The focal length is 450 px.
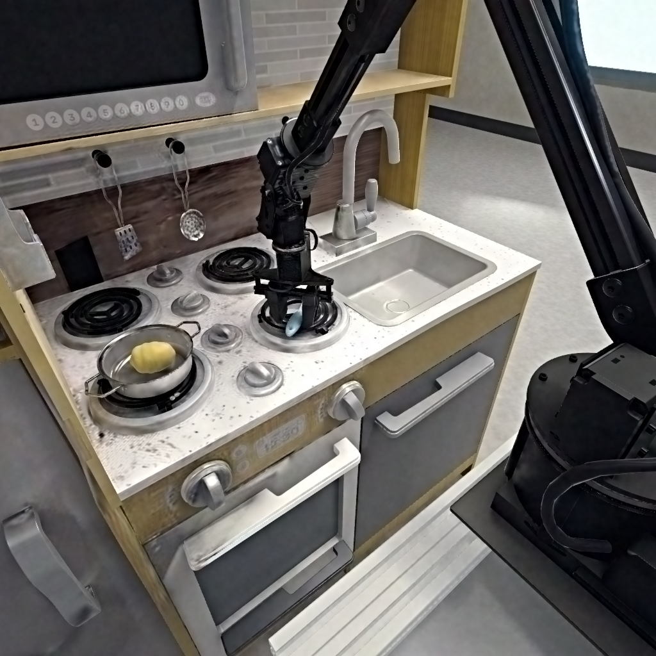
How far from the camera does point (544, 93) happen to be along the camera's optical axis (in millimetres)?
208

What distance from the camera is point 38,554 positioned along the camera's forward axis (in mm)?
357

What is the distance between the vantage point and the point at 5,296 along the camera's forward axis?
0.27 metres

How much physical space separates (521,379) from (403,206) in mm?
754

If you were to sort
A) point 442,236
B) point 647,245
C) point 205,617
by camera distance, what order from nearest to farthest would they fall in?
point 647,245, point 205,617, point 442,236

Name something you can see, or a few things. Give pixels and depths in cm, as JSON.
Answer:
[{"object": "oven door", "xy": [239, 593], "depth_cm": 67.5}, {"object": "silver metal pot", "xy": [130, 385], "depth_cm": 45.3}, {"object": "cabinet door", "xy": [430, 419], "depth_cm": 77.2}, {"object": "panel knob", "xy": [201, 487], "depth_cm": 46.0}, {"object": "silver skimmer", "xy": [198, 236], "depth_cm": 69.3}]

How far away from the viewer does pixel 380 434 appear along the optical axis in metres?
0.68

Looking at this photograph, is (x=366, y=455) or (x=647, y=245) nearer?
(x=647, y=245)

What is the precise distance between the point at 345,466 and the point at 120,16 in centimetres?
55.2

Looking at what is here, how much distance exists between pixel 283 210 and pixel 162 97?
0.579 feet

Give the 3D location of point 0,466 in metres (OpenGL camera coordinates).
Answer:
(-0.247, -0.105, -0.338)

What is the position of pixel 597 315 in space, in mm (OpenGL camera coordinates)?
(985, 46, -1639)

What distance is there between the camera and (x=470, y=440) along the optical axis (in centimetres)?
96.5

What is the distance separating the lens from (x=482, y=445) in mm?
1183

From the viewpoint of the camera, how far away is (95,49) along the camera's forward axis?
0.43m

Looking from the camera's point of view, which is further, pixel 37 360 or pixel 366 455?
pixel 366 455

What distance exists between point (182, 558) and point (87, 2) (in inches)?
22.81

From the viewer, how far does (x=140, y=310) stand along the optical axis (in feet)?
1.98
